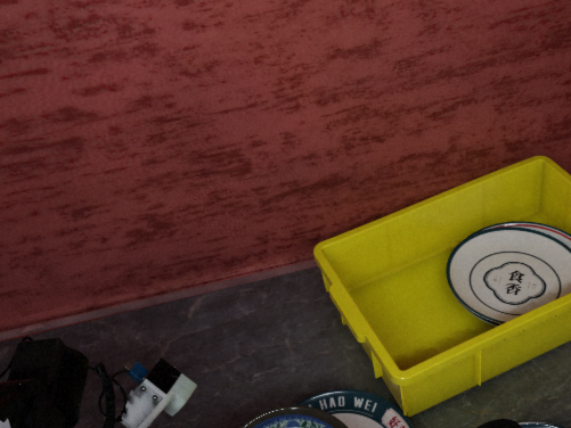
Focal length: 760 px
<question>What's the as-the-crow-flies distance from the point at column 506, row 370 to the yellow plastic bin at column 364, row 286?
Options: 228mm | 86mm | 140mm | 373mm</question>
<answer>228mm</answer>
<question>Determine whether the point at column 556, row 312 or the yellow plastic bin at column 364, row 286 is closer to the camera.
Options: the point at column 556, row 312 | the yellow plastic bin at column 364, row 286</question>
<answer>the point at column 556, row 312</answer>
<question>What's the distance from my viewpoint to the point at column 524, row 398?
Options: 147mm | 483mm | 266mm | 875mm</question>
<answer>875mm</answer>
